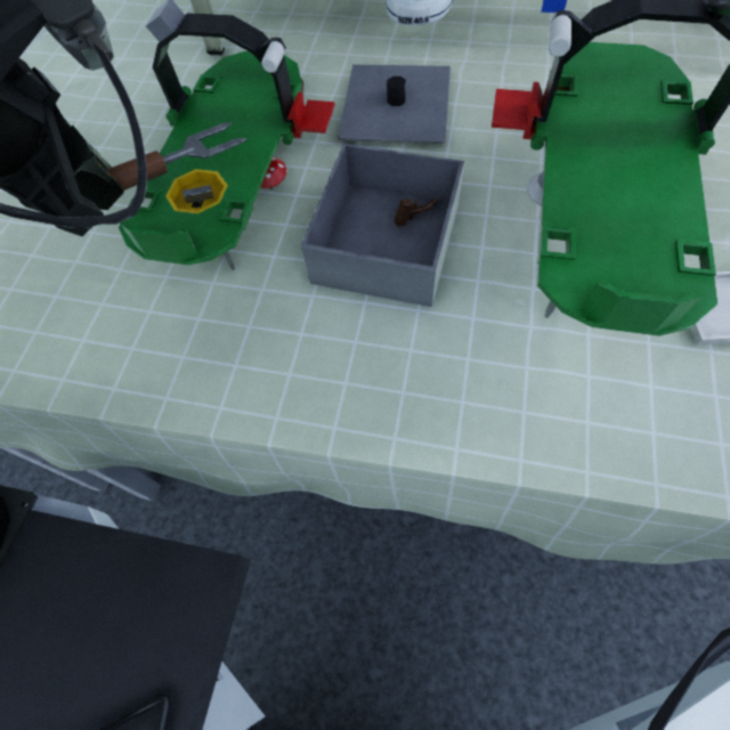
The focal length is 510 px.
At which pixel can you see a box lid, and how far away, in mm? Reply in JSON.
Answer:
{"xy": [381, 88], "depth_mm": 566}

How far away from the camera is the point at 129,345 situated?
441 mm

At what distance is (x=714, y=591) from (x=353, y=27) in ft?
3.82

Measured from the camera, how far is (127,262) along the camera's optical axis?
484 mm

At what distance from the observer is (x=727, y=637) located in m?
0.28

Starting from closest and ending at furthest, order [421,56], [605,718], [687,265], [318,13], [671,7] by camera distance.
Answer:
1. [671,7]
2. [605,718]
3. [687,265]
4. [421,56]
5. [318,13]

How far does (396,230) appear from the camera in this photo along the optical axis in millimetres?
476

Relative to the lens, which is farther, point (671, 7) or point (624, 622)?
point (624, 622)

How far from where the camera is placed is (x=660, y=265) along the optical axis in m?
0.33

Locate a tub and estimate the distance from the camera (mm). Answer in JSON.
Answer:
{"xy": [383, 250], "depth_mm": 466}

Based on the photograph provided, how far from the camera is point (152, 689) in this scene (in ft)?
1.01

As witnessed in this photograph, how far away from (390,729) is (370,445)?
802mm

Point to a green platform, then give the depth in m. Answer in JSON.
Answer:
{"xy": [631, 230], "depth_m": 0.343}

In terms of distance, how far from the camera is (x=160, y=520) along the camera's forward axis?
1117 mm

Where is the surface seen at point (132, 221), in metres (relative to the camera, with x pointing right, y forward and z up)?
(-0.203, 0.445, 0.125)

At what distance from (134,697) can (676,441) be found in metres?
0.40

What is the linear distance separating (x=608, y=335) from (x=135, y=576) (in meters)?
0.40

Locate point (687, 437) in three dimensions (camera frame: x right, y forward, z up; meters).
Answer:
(0.238, 0.376, -0.054)

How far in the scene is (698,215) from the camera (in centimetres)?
34.6

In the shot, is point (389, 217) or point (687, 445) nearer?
point (687, 445)

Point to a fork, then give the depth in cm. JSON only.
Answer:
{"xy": [152, 162], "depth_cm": 38.7}
